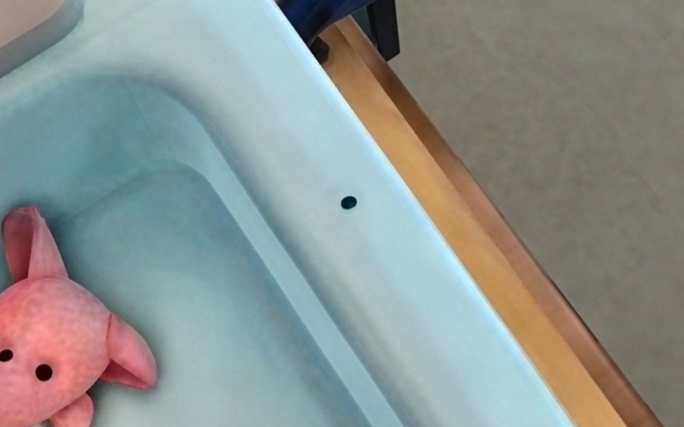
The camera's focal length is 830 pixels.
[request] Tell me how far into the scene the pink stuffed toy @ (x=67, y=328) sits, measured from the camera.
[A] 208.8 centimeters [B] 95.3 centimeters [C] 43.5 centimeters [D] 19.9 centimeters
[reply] D
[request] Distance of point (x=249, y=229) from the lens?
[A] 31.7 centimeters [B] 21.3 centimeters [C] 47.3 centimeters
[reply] B
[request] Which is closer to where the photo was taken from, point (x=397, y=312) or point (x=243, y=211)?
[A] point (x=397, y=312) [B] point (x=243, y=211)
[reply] A
